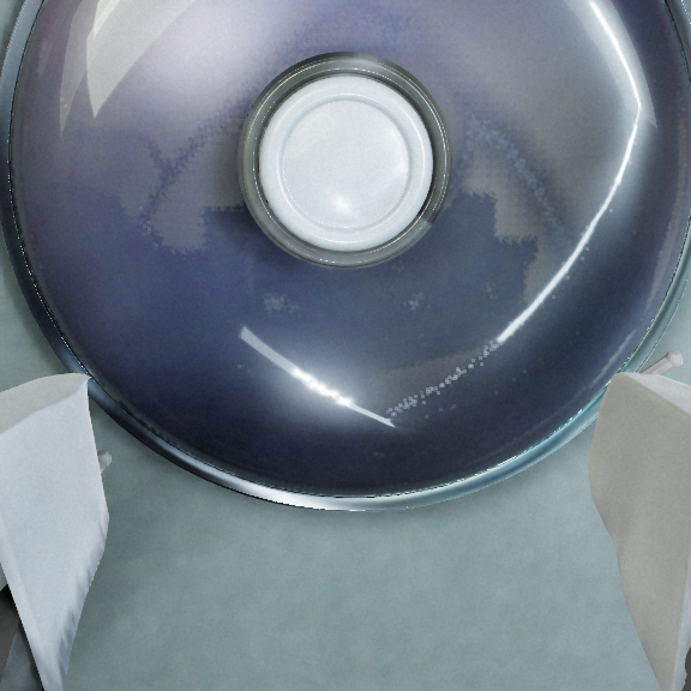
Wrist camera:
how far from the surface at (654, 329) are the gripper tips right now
91 mm
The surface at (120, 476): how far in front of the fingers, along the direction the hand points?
73 mm
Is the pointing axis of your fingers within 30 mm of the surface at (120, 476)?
no
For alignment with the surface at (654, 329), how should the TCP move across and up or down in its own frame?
53 mm right, 16 mm down
